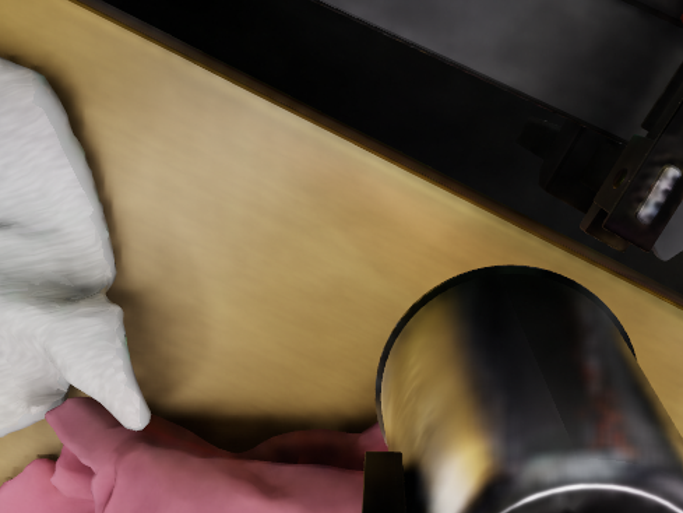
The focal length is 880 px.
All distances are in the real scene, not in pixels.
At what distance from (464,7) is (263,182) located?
0.09m

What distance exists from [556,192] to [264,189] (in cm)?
10.8

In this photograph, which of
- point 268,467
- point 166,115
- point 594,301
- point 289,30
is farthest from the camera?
point 289,30

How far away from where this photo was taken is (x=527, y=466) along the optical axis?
12.5cm

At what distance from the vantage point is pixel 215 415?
0.32m

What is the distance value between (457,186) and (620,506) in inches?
7.88

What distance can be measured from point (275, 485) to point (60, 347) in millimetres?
82

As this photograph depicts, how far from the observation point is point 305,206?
302 mm

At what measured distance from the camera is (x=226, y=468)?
0.27 m

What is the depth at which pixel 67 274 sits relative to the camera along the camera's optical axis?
0.30 meters

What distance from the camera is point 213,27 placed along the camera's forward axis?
1.01 meters

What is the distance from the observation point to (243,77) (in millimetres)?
312

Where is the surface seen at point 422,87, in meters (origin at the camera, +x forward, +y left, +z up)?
(1.010, -0.093, 0.194)

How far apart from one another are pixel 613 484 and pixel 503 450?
17 mm

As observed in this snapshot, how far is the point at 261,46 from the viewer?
101.2 cm

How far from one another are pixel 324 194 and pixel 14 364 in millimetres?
123

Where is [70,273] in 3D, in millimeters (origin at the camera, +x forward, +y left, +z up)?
(303, 92, -6)

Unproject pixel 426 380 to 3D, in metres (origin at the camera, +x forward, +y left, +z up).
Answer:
(0.173, -0.017, -0.025)

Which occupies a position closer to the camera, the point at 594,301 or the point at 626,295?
the point at 594,301

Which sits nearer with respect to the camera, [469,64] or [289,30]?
[469,64]

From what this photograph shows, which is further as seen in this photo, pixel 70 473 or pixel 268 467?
pixel 70 473

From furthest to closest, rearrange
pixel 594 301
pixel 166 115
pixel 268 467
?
pixel 166 115, pixel 268 467, pixel 594 301

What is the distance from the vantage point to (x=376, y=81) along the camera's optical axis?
101.2cm
